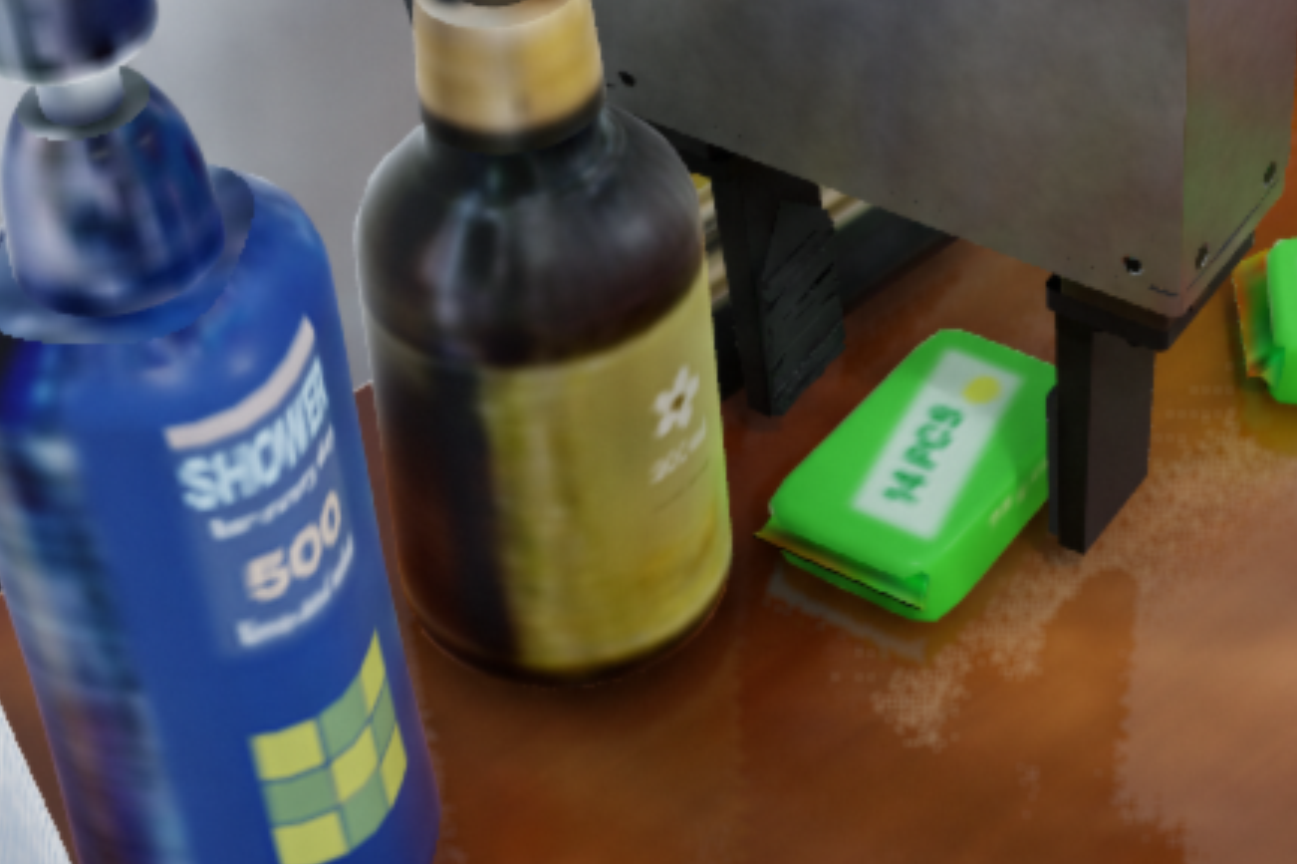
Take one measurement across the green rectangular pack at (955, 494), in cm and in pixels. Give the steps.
Real size ≈ 4.9 cm
Edge pixels: (854, 410), (1011, 541)
Size in the image = √((1011 − 854)² + (541 − 410)²) = 204 px
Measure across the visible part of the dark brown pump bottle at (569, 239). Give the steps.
Real size ≈ 7.1 cm
Edge pixels: (355, 261), (702, 227)
Size in the image = √((702 − 355)² + (261 − 227)²) = 349 px
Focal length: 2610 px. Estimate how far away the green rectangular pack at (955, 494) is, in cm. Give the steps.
Depth = focal length × real size ÷ size in the image = 2610 × 4.9 ÷ 204 = 62.7 cm
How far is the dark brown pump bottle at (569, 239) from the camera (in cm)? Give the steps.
Depth = focal length × real size ÷ size in the image = 2610 × 7.1 ÷ 349 = 53.1 cm
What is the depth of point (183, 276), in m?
0.441
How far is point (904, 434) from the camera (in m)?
0.615
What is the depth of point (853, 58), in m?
0.514
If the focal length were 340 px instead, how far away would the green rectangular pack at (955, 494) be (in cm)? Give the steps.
Depth = focal length × real size ÷ size in the image = 340 × 4.9 ÷ 204 = 8.2 cm
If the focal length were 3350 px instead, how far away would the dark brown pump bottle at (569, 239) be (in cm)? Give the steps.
Depth = focal length × real size ÷ size in the image = 3350 × 7.1 ÷ 349 = 68.2 cm
